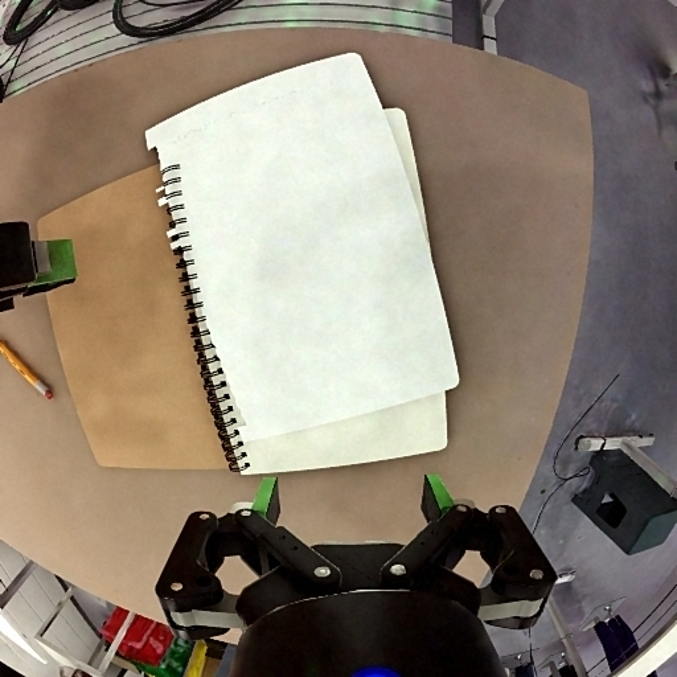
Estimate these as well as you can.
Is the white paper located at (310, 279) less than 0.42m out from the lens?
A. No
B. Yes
B
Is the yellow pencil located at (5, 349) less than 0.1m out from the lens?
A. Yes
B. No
B
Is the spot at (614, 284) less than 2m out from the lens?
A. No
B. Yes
B
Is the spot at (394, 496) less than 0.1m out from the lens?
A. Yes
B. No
B
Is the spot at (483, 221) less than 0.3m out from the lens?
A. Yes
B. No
A
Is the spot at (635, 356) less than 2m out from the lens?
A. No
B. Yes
B
